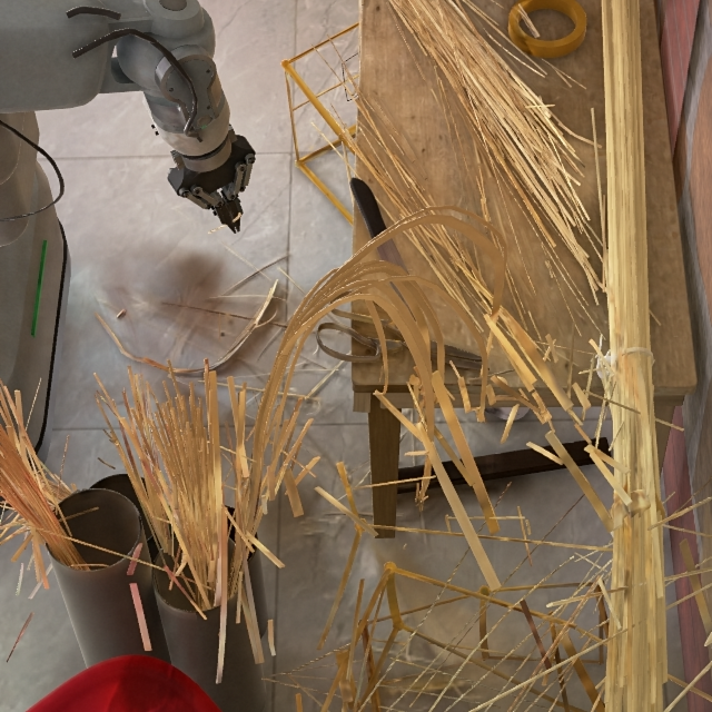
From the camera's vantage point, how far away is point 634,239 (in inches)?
90.51

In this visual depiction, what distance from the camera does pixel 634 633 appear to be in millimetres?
2014

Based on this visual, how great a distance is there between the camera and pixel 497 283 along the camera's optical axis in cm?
201.4

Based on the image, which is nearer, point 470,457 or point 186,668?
point 470,457

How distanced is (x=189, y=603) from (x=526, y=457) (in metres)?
0.550

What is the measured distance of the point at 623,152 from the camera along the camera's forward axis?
2372 mm

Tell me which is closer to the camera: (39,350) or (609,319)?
(609,319)

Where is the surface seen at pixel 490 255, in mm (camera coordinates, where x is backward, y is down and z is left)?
(-1957, -103, -137)

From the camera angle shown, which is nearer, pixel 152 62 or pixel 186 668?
pixel 152 62

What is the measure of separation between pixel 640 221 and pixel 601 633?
1.702 feet

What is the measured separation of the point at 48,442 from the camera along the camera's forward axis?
8.622ft

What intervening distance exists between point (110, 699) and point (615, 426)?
2.115 ft

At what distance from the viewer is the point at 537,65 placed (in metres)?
2.519

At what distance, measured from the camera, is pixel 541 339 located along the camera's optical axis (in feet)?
7.428

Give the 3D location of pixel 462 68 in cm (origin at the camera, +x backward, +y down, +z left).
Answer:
(-251.6, -37.7, -13.9)

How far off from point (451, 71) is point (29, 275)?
62.3 centimetres

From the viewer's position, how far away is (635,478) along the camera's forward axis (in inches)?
83.20

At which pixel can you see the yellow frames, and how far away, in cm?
(347, 676), 206.4 cm

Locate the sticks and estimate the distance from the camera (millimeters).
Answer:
(37, 510), 2067 millimeters
